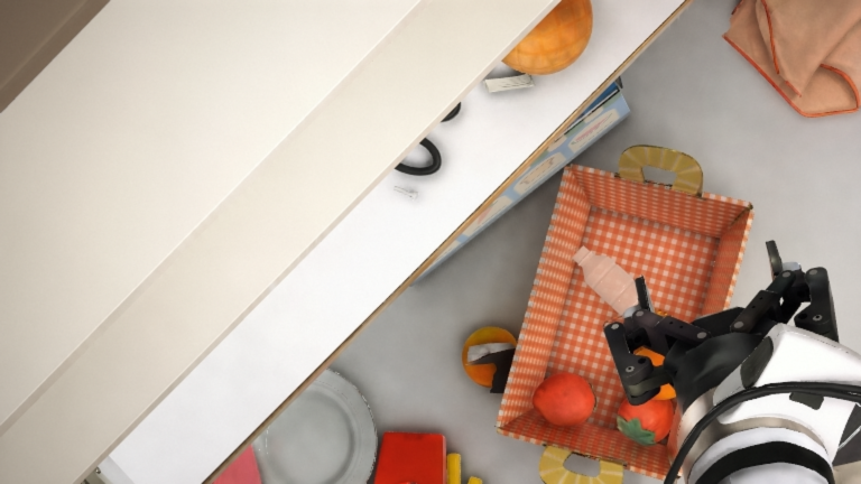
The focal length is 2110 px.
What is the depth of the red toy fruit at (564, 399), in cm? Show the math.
Actual span ≈ 6.1 cm
Edges: (532, 399), (596, 399)
Apparent span = 596 − 532 = 64 px
Depth = focal length × actual span / apparent span = 2110 × 6.1 / 64 = 201.1 cm
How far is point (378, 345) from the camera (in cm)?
212.7
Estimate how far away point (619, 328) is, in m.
1.406
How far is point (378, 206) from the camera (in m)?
1.607
